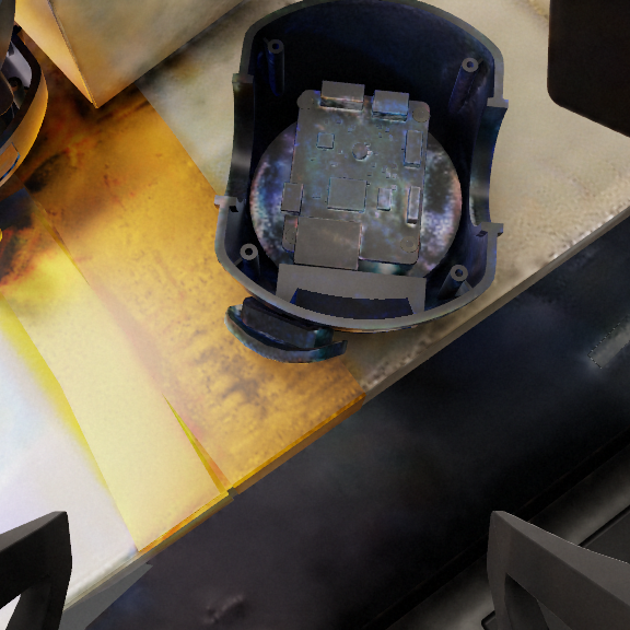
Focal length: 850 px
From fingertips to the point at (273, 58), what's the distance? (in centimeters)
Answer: 14.4 centimeters.
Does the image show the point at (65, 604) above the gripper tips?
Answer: No.
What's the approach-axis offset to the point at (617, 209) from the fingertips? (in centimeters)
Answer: 12.2 centimeters.
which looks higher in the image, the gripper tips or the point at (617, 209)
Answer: The point at (617, 209).
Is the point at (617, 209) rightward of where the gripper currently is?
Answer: Yes.
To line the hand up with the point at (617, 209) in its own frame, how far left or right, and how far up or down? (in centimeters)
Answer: 11.0 centimeters to the right and 4.5 centimeters up.
